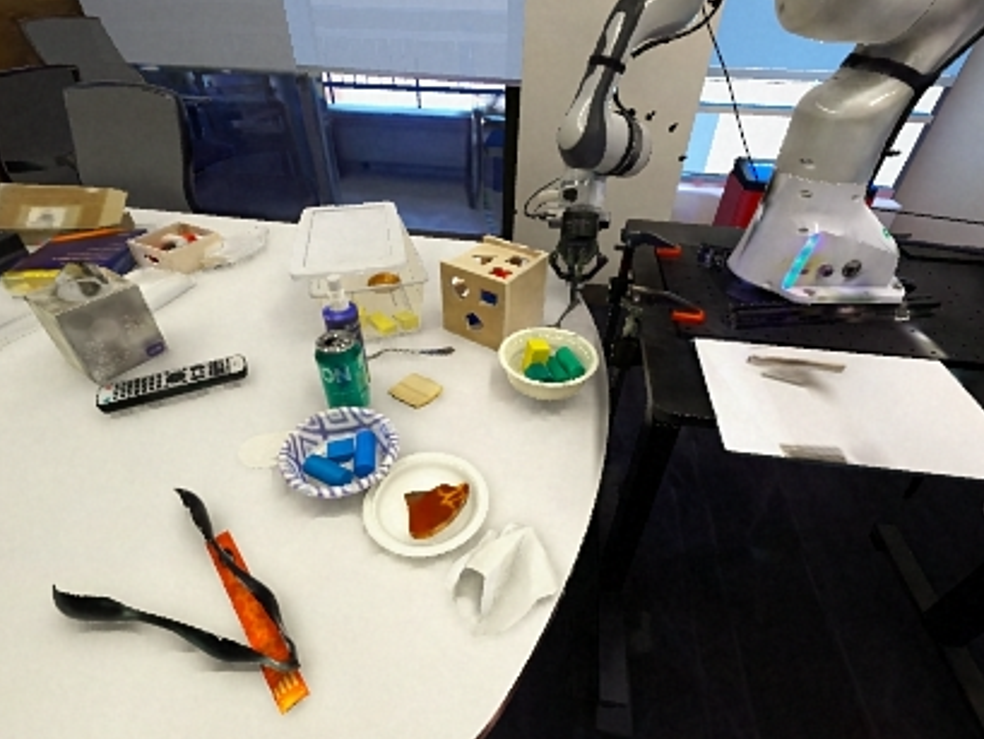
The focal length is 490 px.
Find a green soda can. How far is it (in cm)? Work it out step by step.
Position in the image: (347, 383)
Edges: (334, 330), (348, 406)
Span in pixels = √((348 − 334)² + (406 − 330)²) = 77 px
Real span ≈ 11.1 cm
Depth = focal length × real span / span in pixels = 490 × 11.1 / 77 = 70.6 cm
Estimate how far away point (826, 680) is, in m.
1.142
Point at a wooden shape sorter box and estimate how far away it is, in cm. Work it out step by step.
Position in the image: (518, 290)
Edges: (440, 293), (546, 293)
Span in pixels = 546 − 440 = 106 px
Real span ≈ 19.2 cm
Depth = focal length × real span / span in pixels = 490 × 19.2 / 106 = 88.8 cm
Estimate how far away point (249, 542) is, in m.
0.564
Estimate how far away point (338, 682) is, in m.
0.453
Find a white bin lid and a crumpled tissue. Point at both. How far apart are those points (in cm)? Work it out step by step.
White bin lid: pixel (318, 237), depth ≈ 95.5 cm
Crumpled tissue: pixel (489, 593), depth ≈ 49.9 cm
Difference in the image plane ≈ 60.0 cm
Depth difference = 95.5 − 49.9 = 45.6 cm
Straight-line distance = √(difference in the image plane² + depth difference²) = √(60.0² + 45.6²) = 75.4 cm
